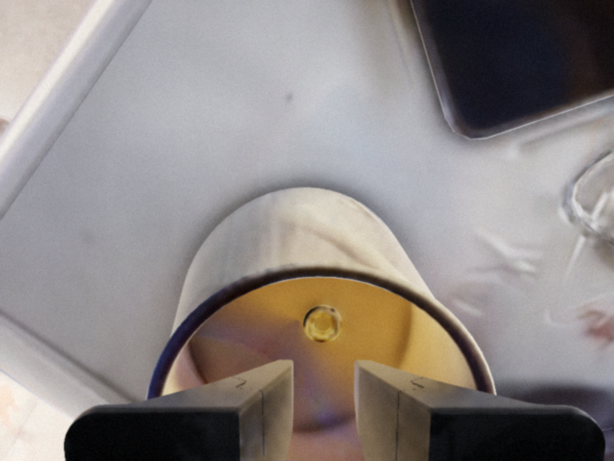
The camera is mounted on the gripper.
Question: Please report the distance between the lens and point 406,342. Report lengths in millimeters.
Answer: About 231 millimeters

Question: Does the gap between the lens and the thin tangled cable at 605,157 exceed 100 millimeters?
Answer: Yes

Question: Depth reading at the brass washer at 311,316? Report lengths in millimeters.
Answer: About 229 millimeters

